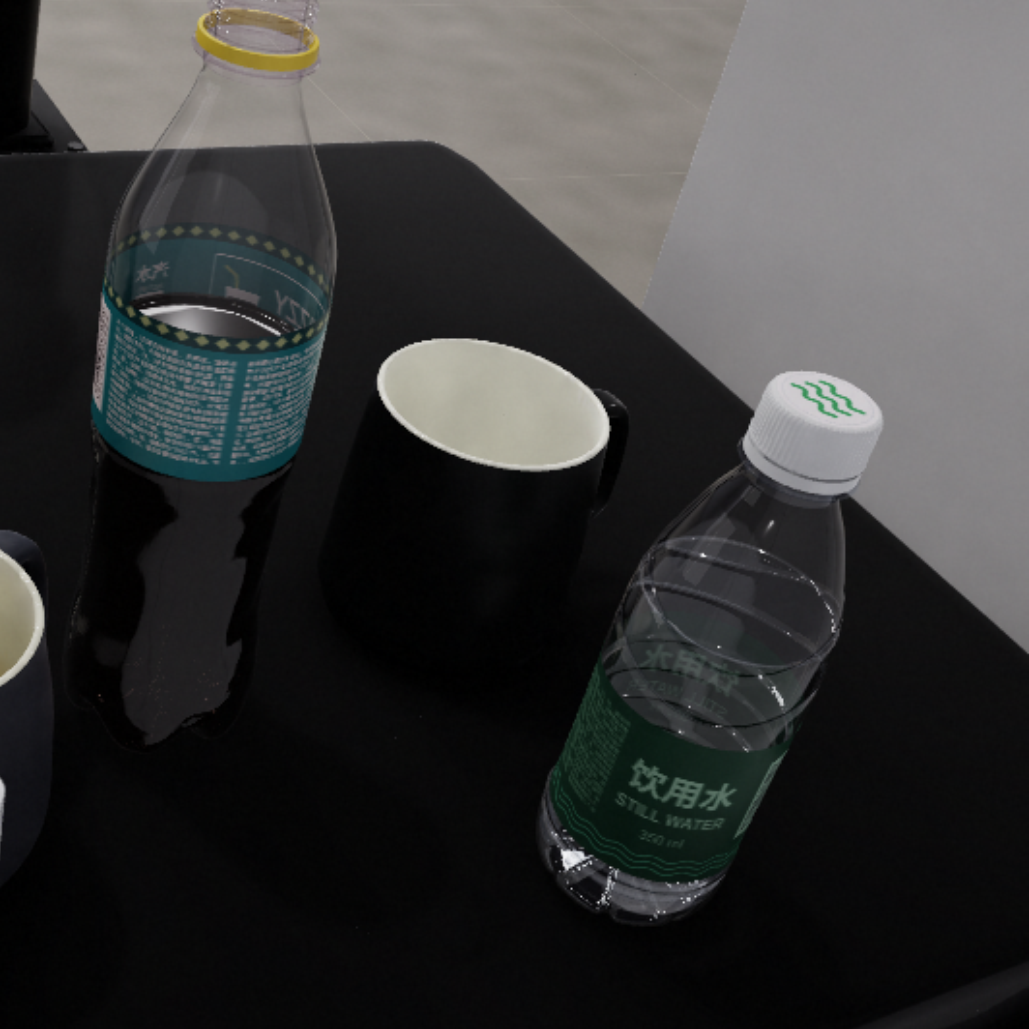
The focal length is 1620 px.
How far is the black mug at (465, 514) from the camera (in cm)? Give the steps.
True size ≈ 12.4 cm
Edges: (414, 670), (521, 350)
Size in the image = √((521 - 414)² + (670 - 350)²) = 337 px
Depth = focal length · true size / size in the image = 1620 · 12.4 / 337 = 59.6 cm
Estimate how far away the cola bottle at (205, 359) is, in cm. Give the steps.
True size ≈ 6.0 cm
Edges: (96, 345), (315, 375)
Size in the image = √((315 - 96)² + (375 - 345)²) = 221 px
Depth = focal length · true size / size in the image = 1620 · 6.0 / 221 = 44.0 cm
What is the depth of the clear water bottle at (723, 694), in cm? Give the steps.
True size ≈ 5.8 cm
Edges: (603, 643), (798, 727)
Size in the image = √((798 - 603)² + (727 - 643)²) = 212 px
Depth = focal length · true size / size in the image = 1620 · 5.8 / 212 = 44.3 cm
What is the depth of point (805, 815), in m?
0.559
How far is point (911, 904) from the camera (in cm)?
53.4
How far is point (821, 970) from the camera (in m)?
0.505
